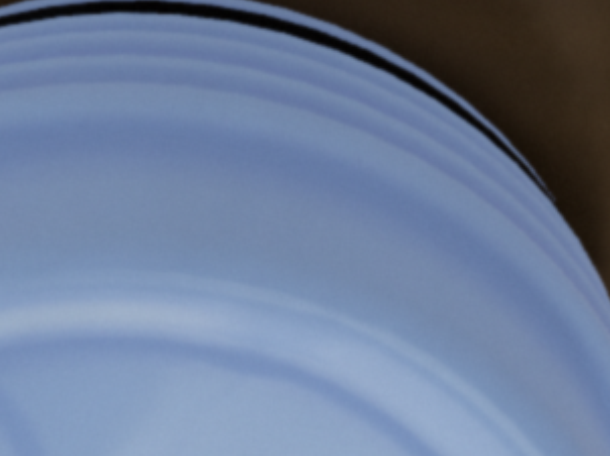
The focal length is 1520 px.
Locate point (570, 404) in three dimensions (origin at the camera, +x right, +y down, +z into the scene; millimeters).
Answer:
(17, 11, 98)

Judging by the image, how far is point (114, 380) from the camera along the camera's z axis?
9.3 cm

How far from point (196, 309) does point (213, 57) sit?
0.073ft

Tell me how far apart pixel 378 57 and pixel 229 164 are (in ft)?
0.081

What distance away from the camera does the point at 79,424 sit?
0.094 meters

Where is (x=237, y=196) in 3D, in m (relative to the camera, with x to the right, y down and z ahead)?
(-0.004, -0.002, 0.092)

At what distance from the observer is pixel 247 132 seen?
9.6cm

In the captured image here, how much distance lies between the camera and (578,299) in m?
0.104

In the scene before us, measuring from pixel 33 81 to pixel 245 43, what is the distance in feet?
0.050

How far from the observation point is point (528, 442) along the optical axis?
0.093 metres

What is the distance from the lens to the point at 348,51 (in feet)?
0.375

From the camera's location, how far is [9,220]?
0.288 ft

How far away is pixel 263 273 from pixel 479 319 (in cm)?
1.5

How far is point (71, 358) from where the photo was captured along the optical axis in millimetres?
92

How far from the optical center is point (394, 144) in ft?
0.332

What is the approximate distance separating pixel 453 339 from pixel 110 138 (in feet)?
0.081

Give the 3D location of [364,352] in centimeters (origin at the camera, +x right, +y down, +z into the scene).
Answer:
(0.4, 0.7, 9.0)
